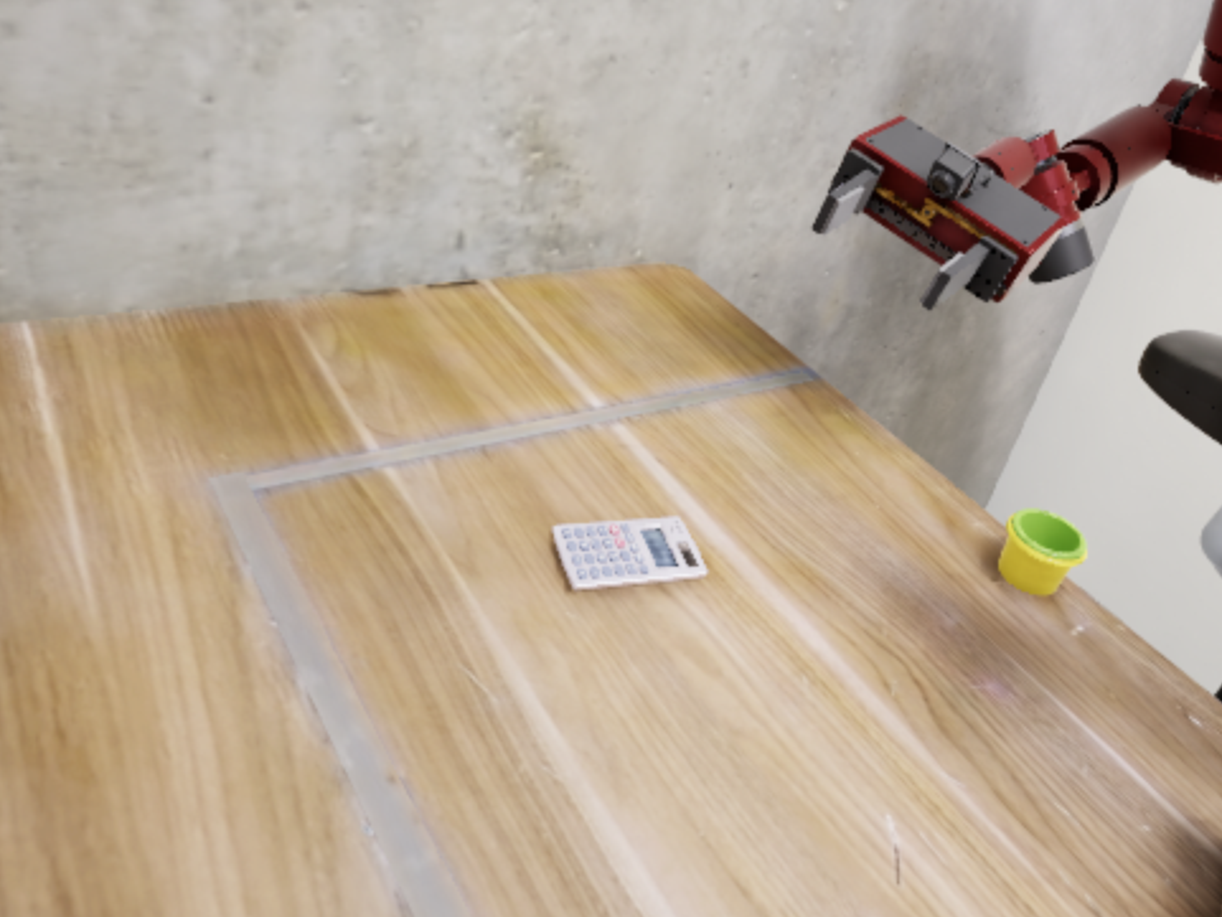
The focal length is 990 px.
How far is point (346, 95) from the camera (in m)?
0.731
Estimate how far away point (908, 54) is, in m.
1.025
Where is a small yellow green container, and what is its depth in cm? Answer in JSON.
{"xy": [1025, 572], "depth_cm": 66.2}
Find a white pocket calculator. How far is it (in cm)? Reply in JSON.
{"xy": [628, 562], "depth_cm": 59.9}
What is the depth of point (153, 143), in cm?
67.7
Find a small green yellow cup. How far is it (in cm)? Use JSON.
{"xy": [1045, 539], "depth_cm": 69.0}
